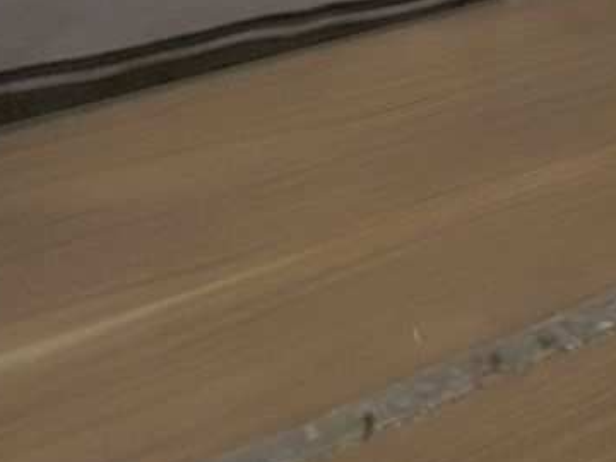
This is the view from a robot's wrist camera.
What's the camera depth reading for point x=158, y=459, in centimetres? Format: JSON
Answer: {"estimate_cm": 31.6}
What depth would a depth sensor at the camera report for point x=156, y=199, in centimetres? Format: JSON
Answer: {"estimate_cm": 43.5}
What distance separates point x=283, y=317 from the camera, in centimetres? Format: JSON
Answer: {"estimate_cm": 36.3}
